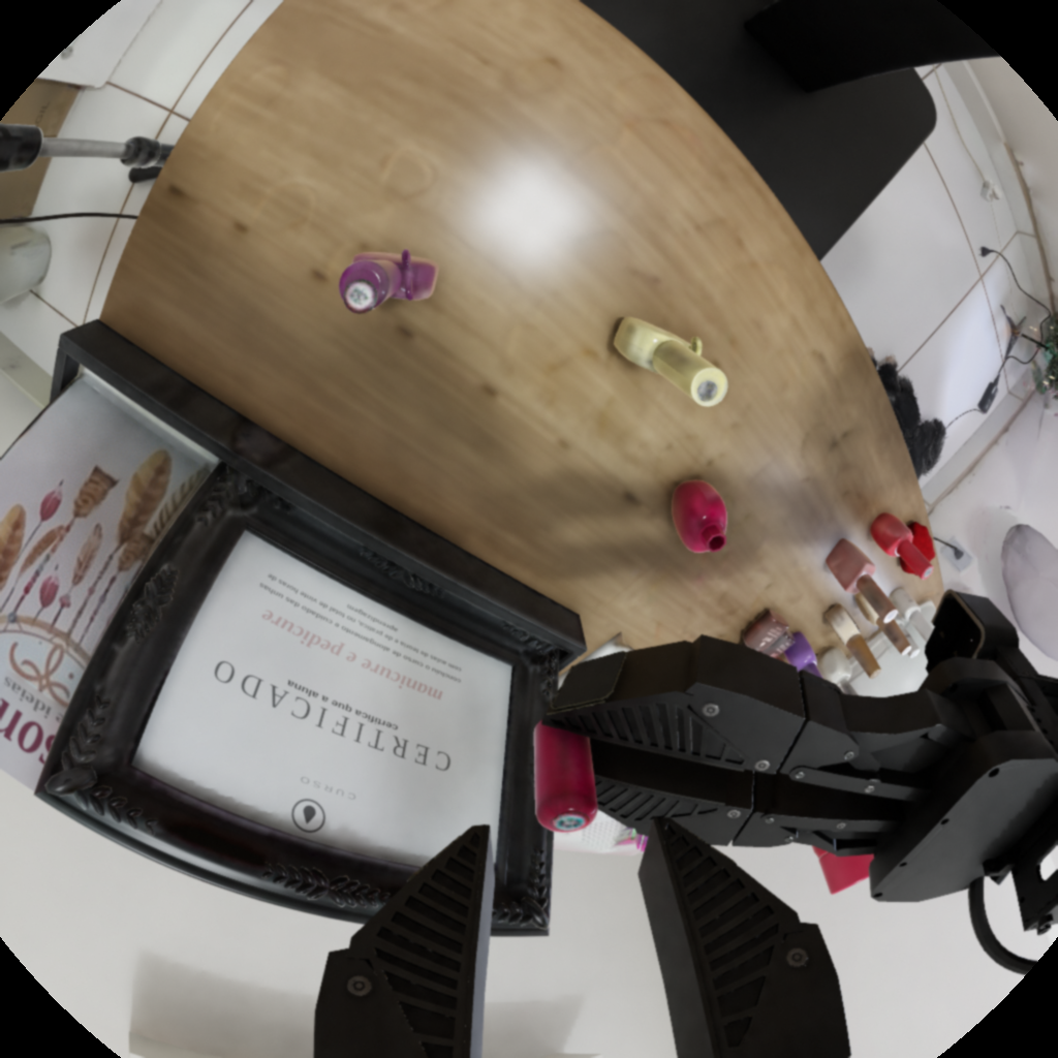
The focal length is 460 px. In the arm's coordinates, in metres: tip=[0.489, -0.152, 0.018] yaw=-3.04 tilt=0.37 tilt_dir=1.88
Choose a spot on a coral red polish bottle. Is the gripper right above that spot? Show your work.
Coral red polish bottle: at (891, 532)
Going straight down, the gripper lands at: (565, 822)
Gap right in the image ≈ 0.298 m
Gap up in the image ≈ -0.043 m, after correcting for the viewing angle (in raw pixels, the point is above the landing spot)
Image right, in the arm's axes = (cos(yaw), sin(yaw)) = (cos(-3.04), sin(-3.04)) = (-0.995, -0.101)
Image up, in the arm's axes = (-sin(yaw), cos(yaw)) = (0.101, -0.995)
Move = gap right · image right + gap up · image up = 0.298 · (-0.995, -0.101) + (-0.043) · (0.101, -0.995) = (-0.301, 0.013) m
New position = tip + move = (0.489, -0.152) + (-0.301, 0.013) = (0.188, -0.139) m
Length of the move = √((-0.301)² + 0.013²) = 0.301 m
Lined up (within 0.02 m)? 0.301 ≥ 0.02, so no
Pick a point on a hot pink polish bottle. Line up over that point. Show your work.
Hot pink polish bottle: at (695, 531)
Going straight down, the gripper lands at: (565, 822)
Gap right in the image ≈ 0.100 m
Gap up in the image ≈ -0.021 m, after correcting for the viewing angle (in raw pixels, the point is above the landing spot)
Image right, in the arm's axes = (cos(yaw), sin(yaw)) = (cos(-3.04), sin(-3.04)) = (-0.995, -0.101)
Image up, in the arm's axes = (-sin(yaw), cos(yaw)) = (0.101, -0.995)
Move = gap right · image right + gap up · image up = 0.100 · (-0.995, -0.101) + (-0.021) · (0.101, -0.995) = (-0.102, 0.011) m
New position = tip + move = (0.489, -0.152) + (-0.102, 0.011) = (0.387, -0.141) m
Length of the move = √((-0.102)² + 0.011²) = 0.103 m
Lined up to begin with (within 0.02 m)? 0.103 ≥ 0.02, so no
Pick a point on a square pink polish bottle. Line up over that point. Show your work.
Square pink polish bottle: at (852, 569)
Going straight down, the gripper lands at: (565, 822)
Gap right in the image ≈ 0.261 m
Gap up in the image ≈ -0.073 m, after correcting for the viewing angle (in raw pixels, the point is above the landing spot)
Image right, in the arm's axes = (cos(yaw), sin(yaw)) = (cos(-3.04), sin(-3.04)) = (-0.995, -0.101)
Image up, in the arm's axes = (-sin(yaw), cos(yaw)) = (0.101, -0.995)
Move = gap right · image right + gap up · image up = 0.261 · (-0.995, -0.101) + (-0.073) · (0.101, -0.995) = (-0.267, 0.046) m
New position = tip + move = (0.489, -0.152) + (-0.267, 0.046) = (0.222, -0.106) m
Length of the move = √((-0.267)² + 0.046²) = 0.271 m
Lined up to begin with (within 0.02 m)? 0.271 ≥ 0.02, so no
